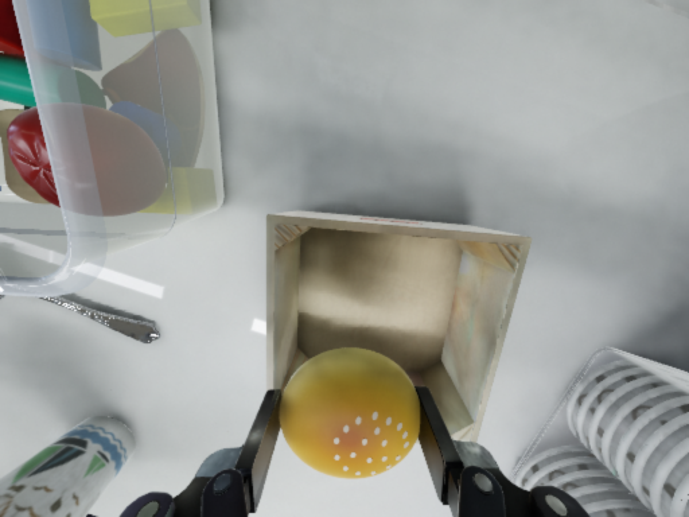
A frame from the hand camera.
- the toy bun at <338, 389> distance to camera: 10.0 centimeters
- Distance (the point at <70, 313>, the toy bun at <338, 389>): 26.6 centimeters
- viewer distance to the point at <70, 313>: 20.8 centimeters
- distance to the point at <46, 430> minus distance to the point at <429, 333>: 5.1 centimeters
